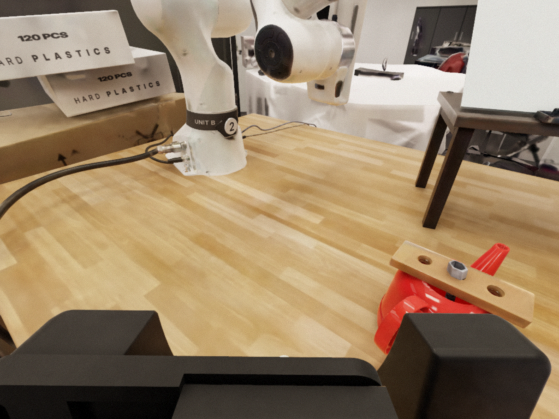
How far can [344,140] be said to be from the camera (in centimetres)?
86.7

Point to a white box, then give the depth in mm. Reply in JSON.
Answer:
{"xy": [70, 31], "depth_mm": 625}

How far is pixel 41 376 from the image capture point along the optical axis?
38 millimetres

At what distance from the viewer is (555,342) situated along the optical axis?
12.04 inches

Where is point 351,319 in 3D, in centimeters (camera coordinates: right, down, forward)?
(8.6, 13.3, 32.6)

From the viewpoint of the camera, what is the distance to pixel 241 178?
63.5 cm

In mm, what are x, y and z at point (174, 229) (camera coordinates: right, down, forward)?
(-182, 35, 470)

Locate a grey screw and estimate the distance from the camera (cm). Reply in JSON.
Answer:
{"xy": [453, 265], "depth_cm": 26.4}

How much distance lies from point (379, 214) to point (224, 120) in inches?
15.04

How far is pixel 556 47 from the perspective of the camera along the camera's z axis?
36.4 centimetres

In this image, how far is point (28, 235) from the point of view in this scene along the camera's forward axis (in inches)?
17.80

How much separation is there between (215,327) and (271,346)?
6.9 centimetres

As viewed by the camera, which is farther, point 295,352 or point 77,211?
point 77,211

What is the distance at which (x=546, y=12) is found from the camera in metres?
0.37

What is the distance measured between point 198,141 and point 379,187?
1.371 feet

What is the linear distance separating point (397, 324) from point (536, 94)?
1.222ft

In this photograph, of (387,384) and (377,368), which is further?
(377,368)

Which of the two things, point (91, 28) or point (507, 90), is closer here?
point (507, 90)

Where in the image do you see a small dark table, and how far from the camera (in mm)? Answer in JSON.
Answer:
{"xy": [464, 123], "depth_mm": 372}

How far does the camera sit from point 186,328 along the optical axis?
314 mm
